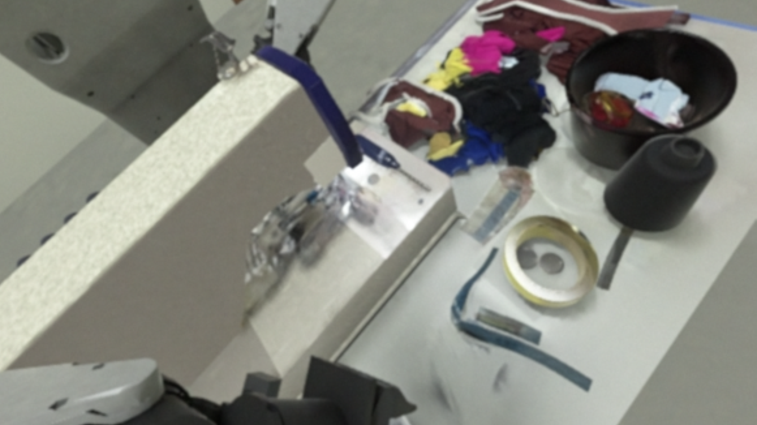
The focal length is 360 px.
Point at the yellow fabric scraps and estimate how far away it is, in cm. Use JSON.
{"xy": [450, 65], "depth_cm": 59.9}
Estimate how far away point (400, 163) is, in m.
0.48
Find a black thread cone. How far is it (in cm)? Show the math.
Location: (648, 189)
Endpoints: (623, 225), (702, 142)
Size in pixels = √((702 − 623)² + (225 − 142)²) = 115 px
Physical size ≈ 12.8 cm
Distance from the camera = focal length × physical size / size in pixels = 360 × 12.8 / 115 = 40.1 cm
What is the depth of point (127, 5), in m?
0.36
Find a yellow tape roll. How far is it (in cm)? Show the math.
Location: (586, 271)
Endpoints: (518, 291), (579, 230)
Size in pixels = √((579 − 518)² + (291 − 230)²) = 86 px
Physical size ≈ 10.0 cm
Distance from the camera = focal length × physical size / size in pixels = 360 × 10.0 / 86 = 41.9 cm
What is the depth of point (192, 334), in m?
0.38
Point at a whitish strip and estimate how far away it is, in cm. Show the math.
Location: (494, 202)
Endpoints: (477, 240), (524, 170)
Size in pixels = √((524 − 477)² + (240 − 170)²) = 84 px
Physical size ≈ 12.6 cm
Distance from the camera = focal length × physical size / size in pixels = 360 × 12.6 / 84 = 54.0 cm
